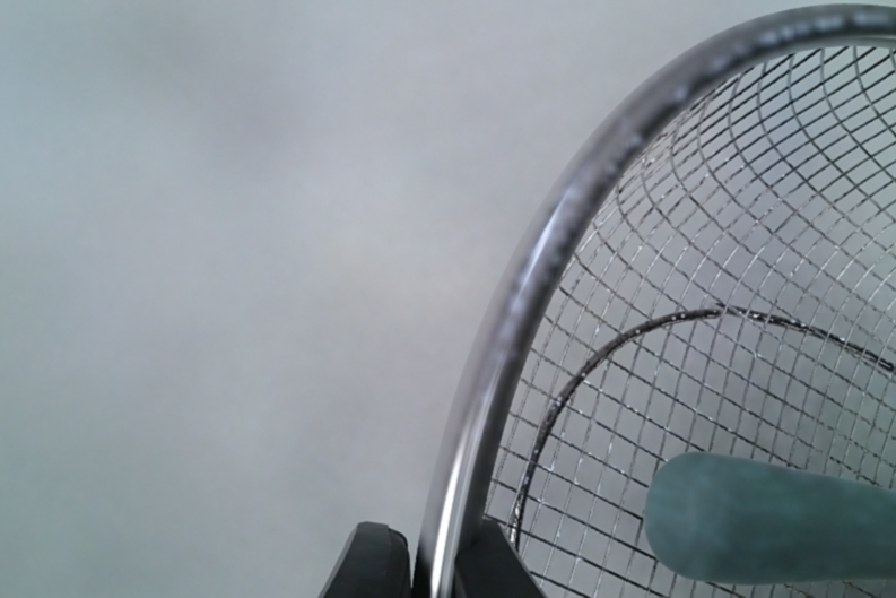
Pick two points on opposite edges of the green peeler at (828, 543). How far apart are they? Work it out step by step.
Real size ≈ 2.2 cm
Endpoints: (824, 582), (837, 476)
Size in the image = √((837 - 824)² + (582 - 476)²) = 107 px
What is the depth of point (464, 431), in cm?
10.9
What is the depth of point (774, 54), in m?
0.142
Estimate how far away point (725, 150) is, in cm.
28.8
